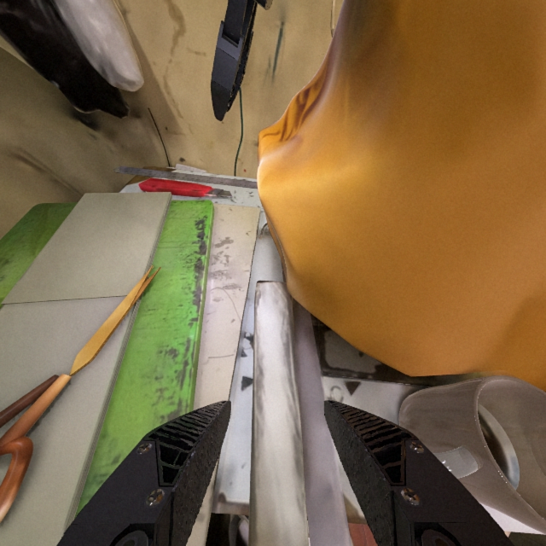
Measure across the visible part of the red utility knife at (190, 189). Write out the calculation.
Physical size ≈ 17.0 cm
Edges: (138, 184), (231, 193)
Size in pixels = sqrt((231 - 138)^2 + (193 - 184)^2) = 93 px
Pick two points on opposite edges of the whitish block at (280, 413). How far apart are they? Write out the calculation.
Physical size ≈ 3.6 cm
Edges: (251, 413), (300, 413)
Size in pixels = 300 - 251 = 49 px
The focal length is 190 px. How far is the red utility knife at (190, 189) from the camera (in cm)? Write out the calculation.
Distance = focal length * physical size / size in pixels = 190 * 17.0 / 93 = 34.7 cm
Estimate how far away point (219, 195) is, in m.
0.360
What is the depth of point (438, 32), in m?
0.062
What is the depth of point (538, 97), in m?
0.061
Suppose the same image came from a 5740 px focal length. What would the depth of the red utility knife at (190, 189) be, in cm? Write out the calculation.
Distance = focal length * physical size / size in pixels = 5740 * 17.0 / 93 = 1049.2 cm
